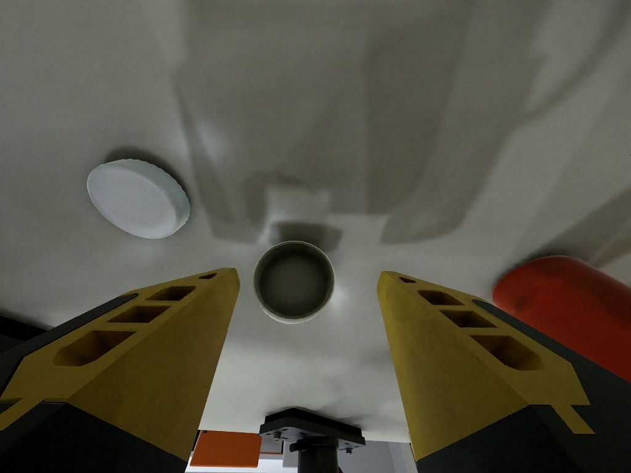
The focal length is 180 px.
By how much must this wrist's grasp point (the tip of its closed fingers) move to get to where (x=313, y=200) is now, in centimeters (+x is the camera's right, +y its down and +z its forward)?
(0.3, -3.9, -0.1)

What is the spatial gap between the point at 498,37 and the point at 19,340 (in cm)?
32.7

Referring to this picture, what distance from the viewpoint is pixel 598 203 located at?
0.097 metres

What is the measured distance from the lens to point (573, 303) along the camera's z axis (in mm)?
94

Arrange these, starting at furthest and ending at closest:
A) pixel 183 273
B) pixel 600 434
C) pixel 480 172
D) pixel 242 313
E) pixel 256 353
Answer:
pixel 256 353 → pixel 242 313 → pixel 183 273 → pixel 480 172 → pixel 600 434

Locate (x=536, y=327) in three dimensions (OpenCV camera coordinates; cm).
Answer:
(12.5, 5.1, 10.4)

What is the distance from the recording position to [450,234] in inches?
4.18

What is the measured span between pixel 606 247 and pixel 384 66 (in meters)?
0.176

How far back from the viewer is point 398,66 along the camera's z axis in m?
0.065

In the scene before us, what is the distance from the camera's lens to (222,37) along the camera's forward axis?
61mm

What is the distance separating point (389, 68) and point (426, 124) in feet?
0.084

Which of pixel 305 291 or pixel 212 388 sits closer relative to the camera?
pixel 305 291

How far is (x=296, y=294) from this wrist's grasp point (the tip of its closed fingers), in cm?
1.1

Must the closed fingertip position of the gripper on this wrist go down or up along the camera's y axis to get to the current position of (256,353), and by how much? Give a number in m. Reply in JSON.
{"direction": "down", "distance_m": 0.094}

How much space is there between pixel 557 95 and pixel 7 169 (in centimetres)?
23.3

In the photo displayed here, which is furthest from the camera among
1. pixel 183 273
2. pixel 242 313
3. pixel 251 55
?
pixel 242 313

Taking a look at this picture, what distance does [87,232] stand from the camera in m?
0.101

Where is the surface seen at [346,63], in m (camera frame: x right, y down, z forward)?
(0.011, -0.061, 0.065)

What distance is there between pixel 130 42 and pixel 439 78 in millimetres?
107

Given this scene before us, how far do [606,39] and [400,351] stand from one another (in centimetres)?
13.1

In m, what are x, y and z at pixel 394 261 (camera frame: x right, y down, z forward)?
(0.050, 0.016, 0.117)

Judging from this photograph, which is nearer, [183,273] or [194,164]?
[194,164]

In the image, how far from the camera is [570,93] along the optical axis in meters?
0.071

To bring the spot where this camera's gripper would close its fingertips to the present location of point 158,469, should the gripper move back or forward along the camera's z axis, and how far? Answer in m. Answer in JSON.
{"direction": "back", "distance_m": 0.045}

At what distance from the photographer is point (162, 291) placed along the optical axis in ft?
0.215

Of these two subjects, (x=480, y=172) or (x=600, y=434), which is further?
(x=480, y=172)

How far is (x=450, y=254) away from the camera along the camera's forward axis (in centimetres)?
11.4
